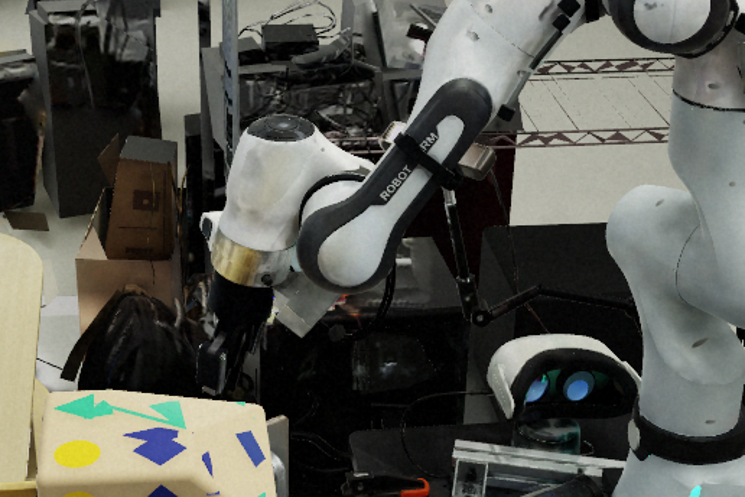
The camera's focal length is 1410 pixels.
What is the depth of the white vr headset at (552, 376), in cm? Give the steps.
Actual size ≈ 19.8 cm
Opposite edges: (486, 378), (638, 375)
Apparent size = √((638 - 486)² + (378 - 375)²) = 152 px
Distance from the camera = focal length × actual size / apparent size = 1410 × 19.8 / 152 = 183.7 cm
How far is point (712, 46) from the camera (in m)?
1.332
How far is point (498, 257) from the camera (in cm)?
313.9
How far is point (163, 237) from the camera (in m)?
3.247
